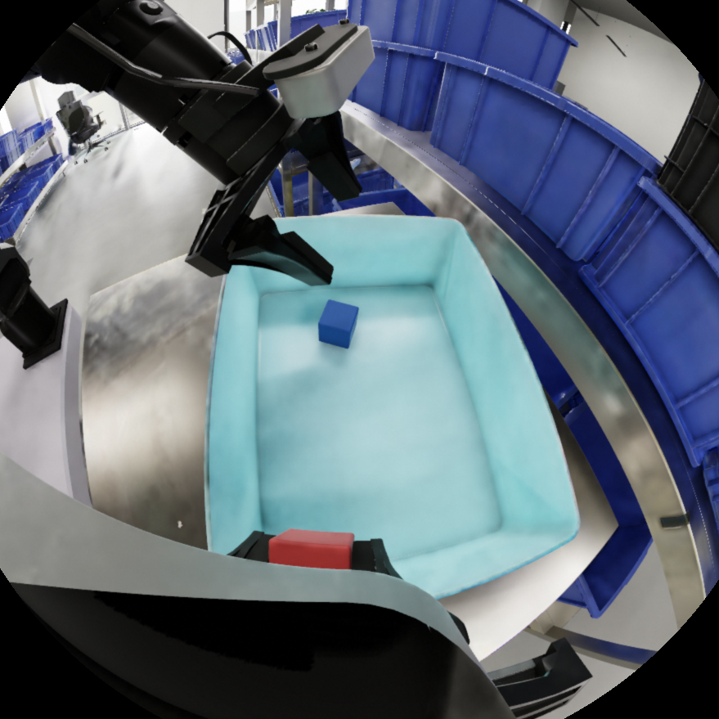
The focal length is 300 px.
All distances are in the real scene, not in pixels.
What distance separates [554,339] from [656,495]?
0.231 metres

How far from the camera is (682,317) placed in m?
0.169

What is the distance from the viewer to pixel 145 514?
0.694 ft

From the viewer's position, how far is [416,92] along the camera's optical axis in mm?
360

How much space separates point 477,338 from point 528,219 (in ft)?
0.658

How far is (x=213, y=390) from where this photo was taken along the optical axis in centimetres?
18.0

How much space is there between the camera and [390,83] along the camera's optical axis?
393mm

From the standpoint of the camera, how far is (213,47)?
7.3 cm

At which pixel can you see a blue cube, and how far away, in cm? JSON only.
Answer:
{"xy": [341, 325], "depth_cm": 28.9}

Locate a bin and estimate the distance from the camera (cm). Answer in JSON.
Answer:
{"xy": [524, 121], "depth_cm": 24.2}

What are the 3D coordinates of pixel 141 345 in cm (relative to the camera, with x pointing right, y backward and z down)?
(-26.8, -29.6, -1.2)

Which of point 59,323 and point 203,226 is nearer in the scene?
point 203,226

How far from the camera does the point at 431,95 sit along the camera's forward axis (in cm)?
36.6

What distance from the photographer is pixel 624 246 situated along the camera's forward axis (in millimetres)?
212

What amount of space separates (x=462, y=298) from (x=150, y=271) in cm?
43.1

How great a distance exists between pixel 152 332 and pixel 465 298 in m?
0.373

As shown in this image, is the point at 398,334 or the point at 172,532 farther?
the point at 398,334

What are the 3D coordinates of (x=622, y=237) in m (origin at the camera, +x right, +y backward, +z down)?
(0.288, -0.211, -0.127)
